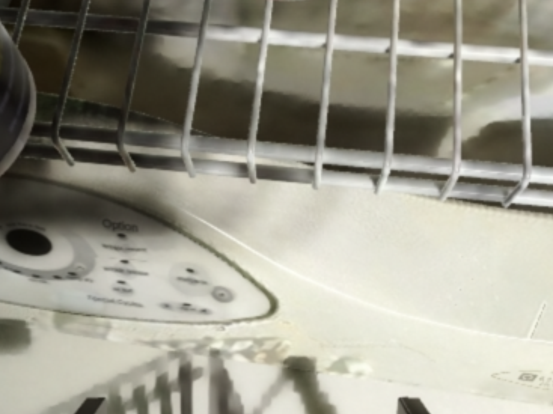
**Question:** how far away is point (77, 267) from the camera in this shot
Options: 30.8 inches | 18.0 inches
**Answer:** 18.0 inches

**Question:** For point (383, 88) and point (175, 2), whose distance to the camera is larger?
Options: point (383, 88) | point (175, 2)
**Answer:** point (383, 88)

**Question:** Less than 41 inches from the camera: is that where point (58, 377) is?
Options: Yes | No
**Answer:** Yes

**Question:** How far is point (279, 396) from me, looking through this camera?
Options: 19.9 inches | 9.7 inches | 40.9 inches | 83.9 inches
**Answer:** 19.9 inches

